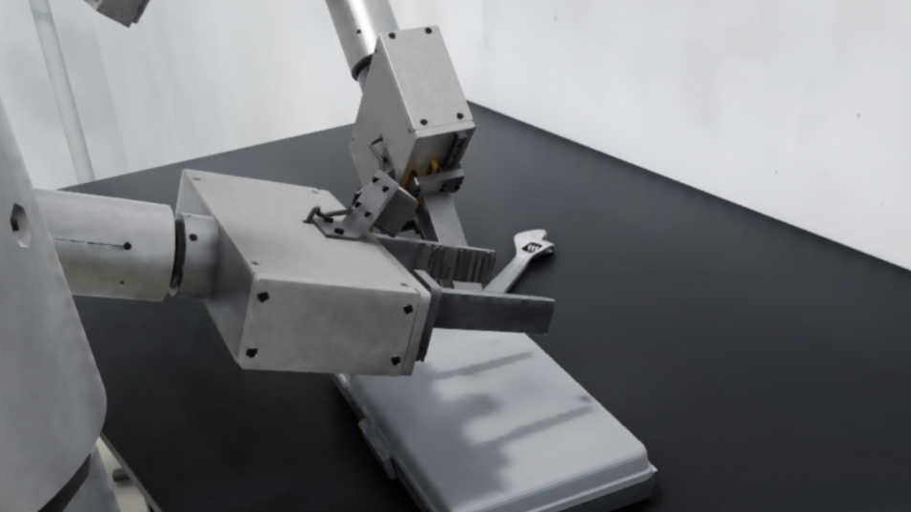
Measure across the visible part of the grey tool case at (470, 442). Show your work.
Physical size ~ 13.0 cm
Edges: (389, 478), (587, 392)
Size in pixels = sqrt((587 - 389)**2 + (478 - 392)**2) = 216 px
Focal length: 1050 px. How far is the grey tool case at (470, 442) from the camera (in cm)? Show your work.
Depth = focal length * physical size / size in pixels = 1050 * 13.0 / 216 = 63.2 cm
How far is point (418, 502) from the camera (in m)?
0.600
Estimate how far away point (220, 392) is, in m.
0.731
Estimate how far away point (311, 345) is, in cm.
47.9
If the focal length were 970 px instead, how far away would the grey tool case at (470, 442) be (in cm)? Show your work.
Depth = focal length * physical size / size in pixels = 970 * 13.0 / 216 = 58.4 cm
